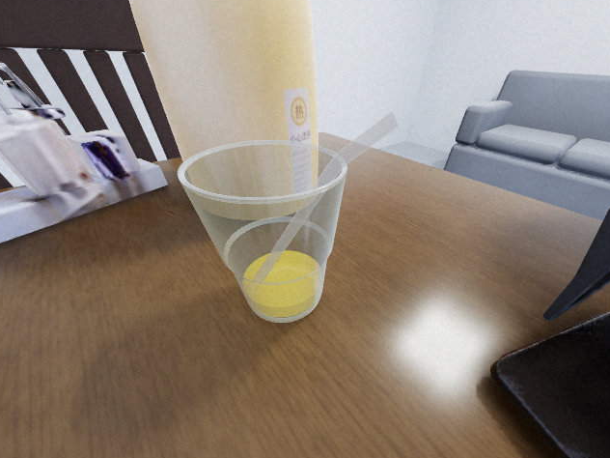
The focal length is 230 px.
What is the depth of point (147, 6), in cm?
16.2
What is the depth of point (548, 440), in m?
0.112
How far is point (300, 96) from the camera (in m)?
0.215
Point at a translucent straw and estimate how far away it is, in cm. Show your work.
Position in the image: (374, 130)
Endpoints: (316, 181), (394, 117)
Apparent size = sqrt((394 - 316)^2 + (181 - 117)^2) = 101 px
True size ≈ 4.5 cm
Depth = focal length * true size / apparent size = 230 * 4.5 / 101 = 10.2 cm
